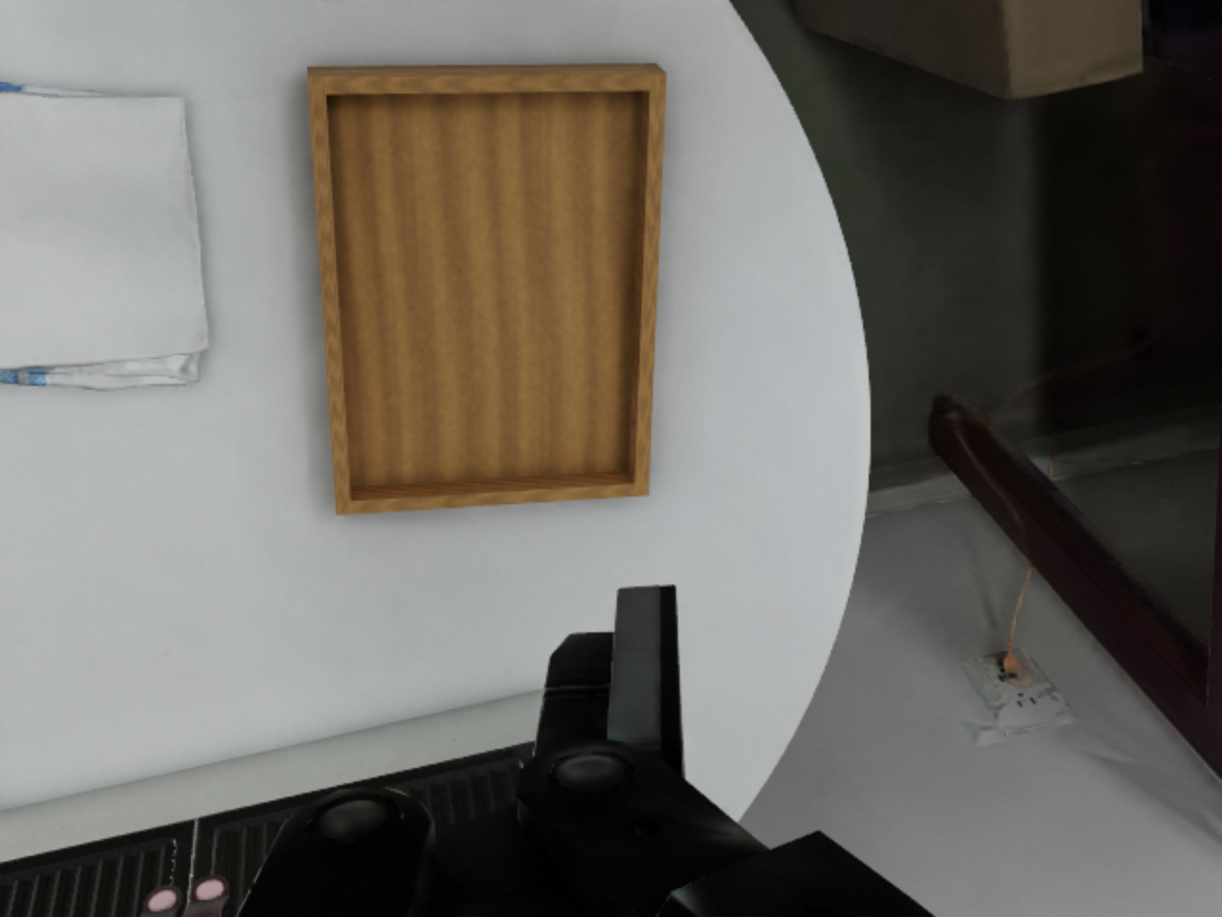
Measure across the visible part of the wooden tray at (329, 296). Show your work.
Real size: about 23.2 cm
Edge pixels: (315, 69), (344, 515)
Size in the image = sqrt((344 - 315)^2 + (515 - 69)^2) = 447 px
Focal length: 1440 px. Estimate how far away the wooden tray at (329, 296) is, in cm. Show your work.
Depth = focal length * real size / size in the image = 1440 * 23.2 / 447 = 74.7 cm
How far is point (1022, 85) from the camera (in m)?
1.046
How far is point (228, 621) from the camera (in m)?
0.809
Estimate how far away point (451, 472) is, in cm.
78.4
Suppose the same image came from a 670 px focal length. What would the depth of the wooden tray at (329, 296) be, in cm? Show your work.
Depth = focal length * real size / size in the image = 670 * 23.2 / 447 = 34.8 cm
